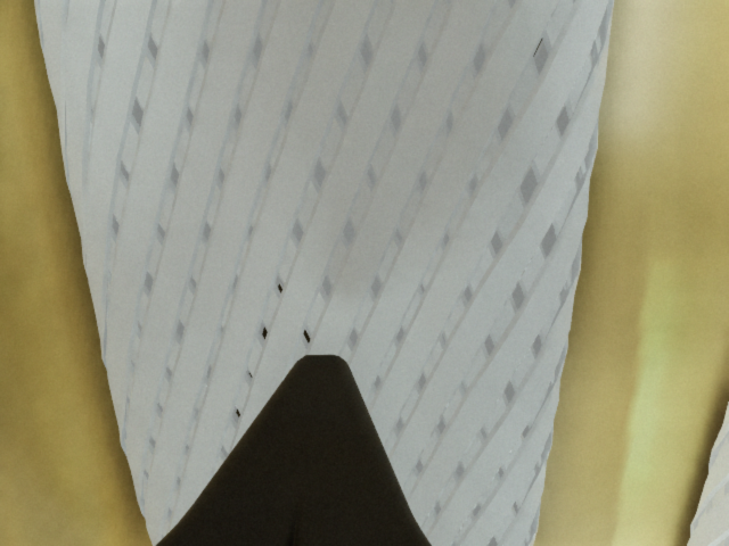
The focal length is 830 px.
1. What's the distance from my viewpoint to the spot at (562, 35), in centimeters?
8 cm
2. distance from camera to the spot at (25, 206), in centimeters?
10 cm
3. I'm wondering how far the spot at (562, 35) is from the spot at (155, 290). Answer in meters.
0.06 m
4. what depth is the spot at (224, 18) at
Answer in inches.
3 in
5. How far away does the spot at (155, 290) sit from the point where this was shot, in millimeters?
101 mm
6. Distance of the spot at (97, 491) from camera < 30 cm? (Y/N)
Y
